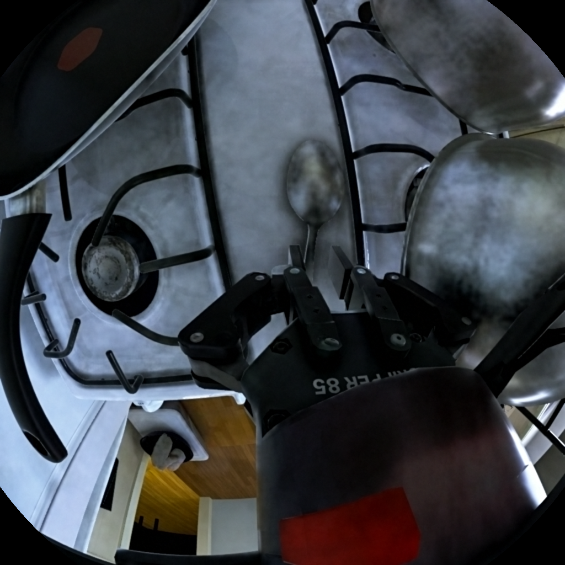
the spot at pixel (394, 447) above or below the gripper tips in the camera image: Below
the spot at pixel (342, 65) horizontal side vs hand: Right
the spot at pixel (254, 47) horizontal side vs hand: Left
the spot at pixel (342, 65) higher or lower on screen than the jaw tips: Higher
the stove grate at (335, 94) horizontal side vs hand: Right
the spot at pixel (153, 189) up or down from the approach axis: Up
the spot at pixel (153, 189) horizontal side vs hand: Left
